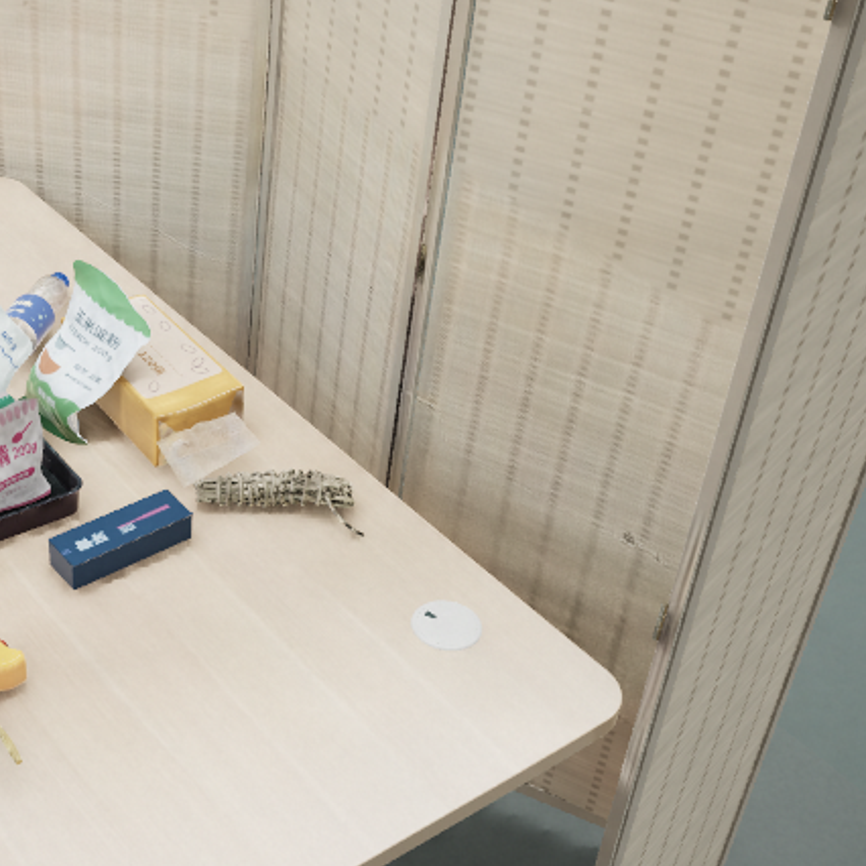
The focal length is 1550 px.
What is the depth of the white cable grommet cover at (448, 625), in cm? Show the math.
True span ≈ 7.7 cm
Opposite edges: (411, 625), (481, 625)
Apparent span = 481 - 411 = 70 px
Distance from the camera = focal length · true span / apparent span = 1550 · 7.7 / 70 = 170.5 cm
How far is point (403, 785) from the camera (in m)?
1.520
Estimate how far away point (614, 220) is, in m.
1.858
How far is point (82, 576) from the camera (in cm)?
171.6
